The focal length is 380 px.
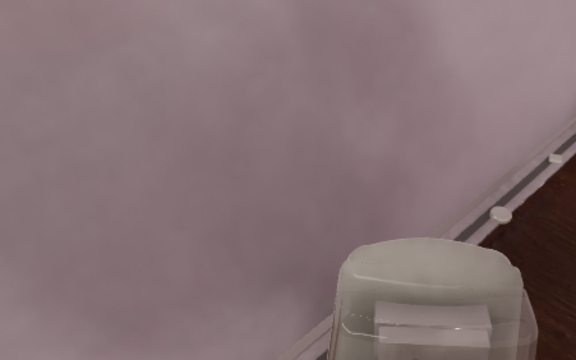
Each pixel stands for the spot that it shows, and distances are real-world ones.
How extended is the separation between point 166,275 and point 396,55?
0.481ft

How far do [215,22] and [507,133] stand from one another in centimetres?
29.6

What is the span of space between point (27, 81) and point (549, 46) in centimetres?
34.7

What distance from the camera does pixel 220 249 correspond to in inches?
7.05

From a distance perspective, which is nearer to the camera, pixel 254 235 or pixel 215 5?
pixel 215 5

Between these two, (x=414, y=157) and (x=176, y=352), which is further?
(x=414, y=157)

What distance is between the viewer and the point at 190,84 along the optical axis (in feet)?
0.44

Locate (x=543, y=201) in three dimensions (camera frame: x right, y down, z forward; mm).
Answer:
(267, 21, 349)

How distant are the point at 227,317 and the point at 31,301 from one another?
90 mm

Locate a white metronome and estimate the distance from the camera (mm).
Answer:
(400, 254), 91 mm

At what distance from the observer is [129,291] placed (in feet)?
0.53

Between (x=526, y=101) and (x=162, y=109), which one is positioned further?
(x=526, y=101)

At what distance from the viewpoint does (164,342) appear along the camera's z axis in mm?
188

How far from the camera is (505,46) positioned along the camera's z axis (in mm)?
242

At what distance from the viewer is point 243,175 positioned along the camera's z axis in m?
0.17

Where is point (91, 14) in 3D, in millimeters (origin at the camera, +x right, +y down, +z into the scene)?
(-49, -43, 111)

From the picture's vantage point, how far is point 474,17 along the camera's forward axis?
0.674ft

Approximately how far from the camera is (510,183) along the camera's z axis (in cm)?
37.3
